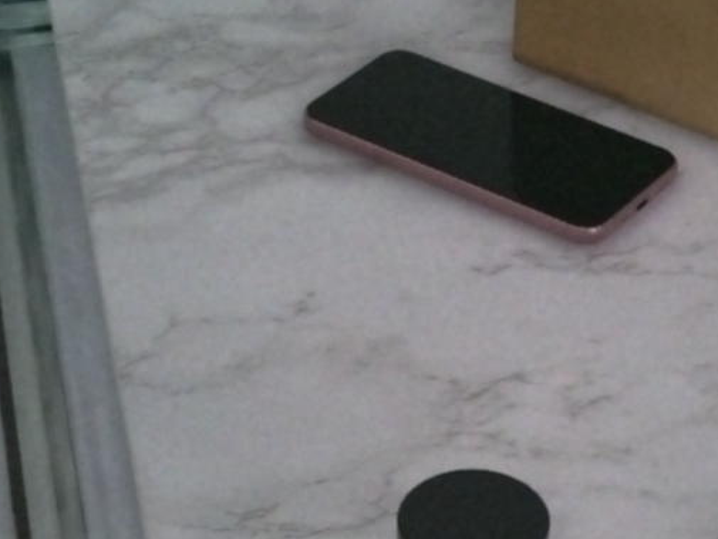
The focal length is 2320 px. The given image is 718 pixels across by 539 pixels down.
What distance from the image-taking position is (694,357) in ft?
2.814

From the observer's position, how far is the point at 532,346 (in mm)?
864

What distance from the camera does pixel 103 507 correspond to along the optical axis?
820 mm

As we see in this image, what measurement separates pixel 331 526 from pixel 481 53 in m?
0.321

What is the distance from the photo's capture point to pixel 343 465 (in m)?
0.810

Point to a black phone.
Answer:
(485, 155)

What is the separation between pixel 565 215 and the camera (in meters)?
0.917

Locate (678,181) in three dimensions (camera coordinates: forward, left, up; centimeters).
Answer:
(95.4, -13.2, 3.6)

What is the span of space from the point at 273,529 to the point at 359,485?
0.120 ft

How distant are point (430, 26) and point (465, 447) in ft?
0.976

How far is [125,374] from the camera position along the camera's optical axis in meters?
0.853

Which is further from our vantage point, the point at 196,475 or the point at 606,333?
the point at 606,333

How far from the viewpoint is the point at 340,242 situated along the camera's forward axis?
920 mm

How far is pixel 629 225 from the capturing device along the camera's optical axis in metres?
0.928

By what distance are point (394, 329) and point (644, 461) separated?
0.117 m

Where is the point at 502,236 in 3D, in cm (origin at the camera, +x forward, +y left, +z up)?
(92.2, -5.7, 1.3)
